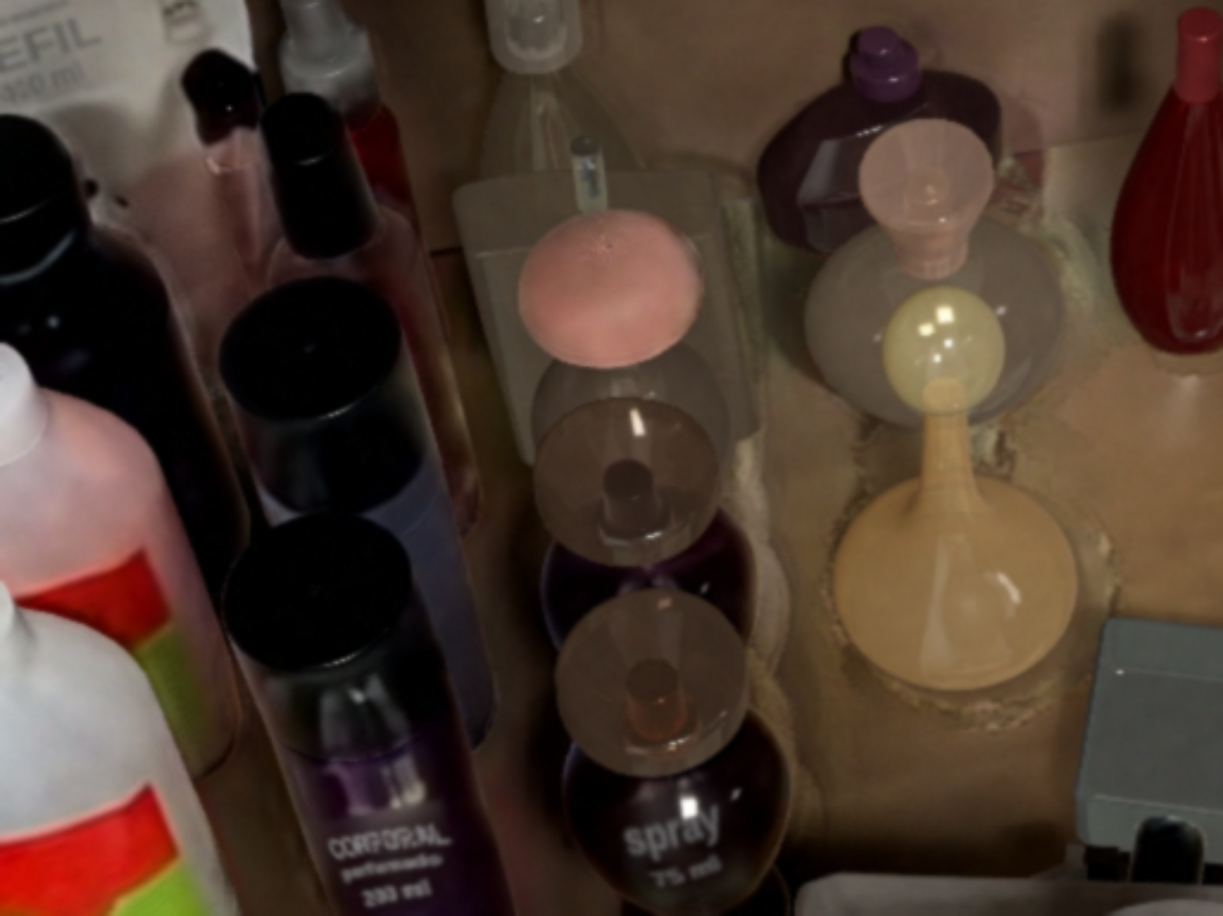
[request] How broad is the round cream perfume bottle at pixel 1000,586?
A. 1.5 in B. 2.8 in C. 0.9 in
[reply] B. 2.8 in
[request] Let me know the depth of the round cream perfume bottle at pixel 1000,586.
A. 40.7 in B. 23.1 in C. 71.8 in D. 13.1 in
[reply] A. 40.7 in
